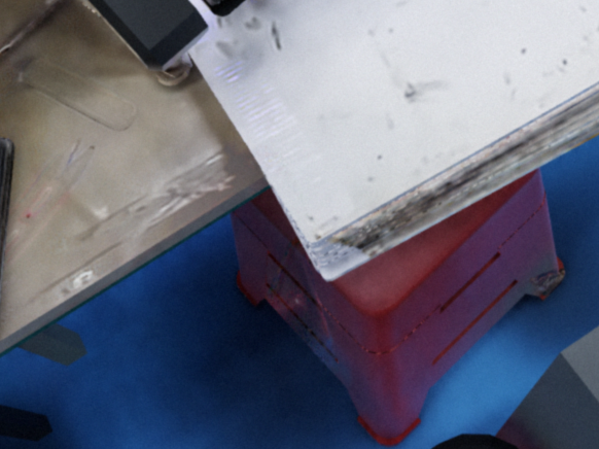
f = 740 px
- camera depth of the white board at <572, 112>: 439 mm
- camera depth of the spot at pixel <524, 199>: 814 mm
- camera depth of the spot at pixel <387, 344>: 829 mm
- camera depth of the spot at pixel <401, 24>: 464 mm
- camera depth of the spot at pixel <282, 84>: 462 mm
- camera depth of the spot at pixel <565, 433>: 547 mm
